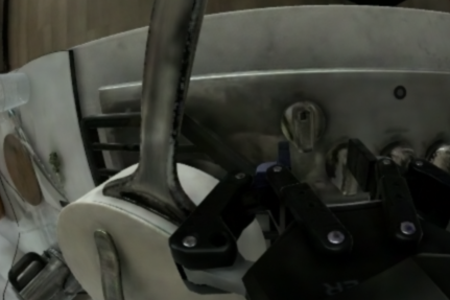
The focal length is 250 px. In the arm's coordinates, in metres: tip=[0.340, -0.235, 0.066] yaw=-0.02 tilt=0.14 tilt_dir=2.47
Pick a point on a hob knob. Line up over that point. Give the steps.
Hob knob: at (300, 124)
Spot straight below the gripper: (313, 128)
Gap right in the picture ~ -0.013 m
Gap up in the picture ~ 0.008 m
Picture right, in the arm's axes = (cos(yaw), sin(yaw)) = (cos(-0.02), sin(-0.02)) = (1.000, -0.020)
Picture up, in the arm's axes = (-sin(yaw), cos(yaw)) = (0.020, 1.000)
Move = gap right * picture right + gap up * picture up = -0.013 * (1.000, -0.020) + 0.008 * (0.020, 1.000) = (-0.013, 0.008) m
New position = tip + move = (0.340, -0.235) + (-0.013, 0.008) = (0.327, -0.227) m
Length of the move = sqrt((-0.013)**2 + 0.008**2) = 0.015 m
Lined up before moving (within 0.02 m)? 0.015 < 0.02, so yes
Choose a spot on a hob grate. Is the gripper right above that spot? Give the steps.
Hob grate: at (92, 143)
Spot straight below the gripper: (313, 128)
Gap right in the picture ~ -0.268 m
Gap up in the picture ~ -0.019 m
Picture right, in the arm's axes = (cos(yaw), sin(yaw)) = (cos(-0.02), sin(-0.02)) = (1.000, -0.020)
Picture up, in the arm's axes = (-sin(yaw), cos(yaw)) = (0.020, 1.000)
Move = gap right * picture right + gap up * picture up = -0.268 * (1.000, -0.020) + (-0.019) * (0.020, 1.000) = (-0.268, -0.014) m
New position = tip + move = (0.340, -0.235) + (-0.268, -0.014) = (0.072, -0.249) m
Length of the move = sqrt((-0.268)**2 + (-0.014)**2) = 0.268 m
Lined up (within 0.02 m)? 0.268 >= 0.02, so no
